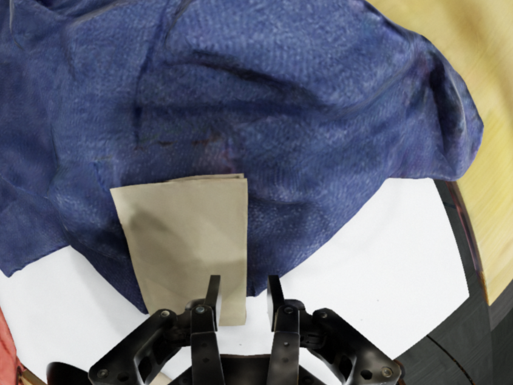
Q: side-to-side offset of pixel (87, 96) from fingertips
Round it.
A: left: 13 centimetres
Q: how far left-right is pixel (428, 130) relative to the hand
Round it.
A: right: 18 centimetres
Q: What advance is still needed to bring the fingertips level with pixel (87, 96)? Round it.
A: 4 centimetres
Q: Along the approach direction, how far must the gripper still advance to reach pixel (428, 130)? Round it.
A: 5 centimetres
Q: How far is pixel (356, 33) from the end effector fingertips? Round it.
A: 20 centimetres
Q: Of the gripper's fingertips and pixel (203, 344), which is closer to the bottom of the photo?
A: pixel (203, 344)
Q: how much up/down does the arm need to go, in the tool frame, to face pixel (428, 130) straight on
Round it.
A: up: 12 centimetres
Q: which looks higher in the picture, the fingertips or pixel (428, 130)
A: pixel (428, 130)
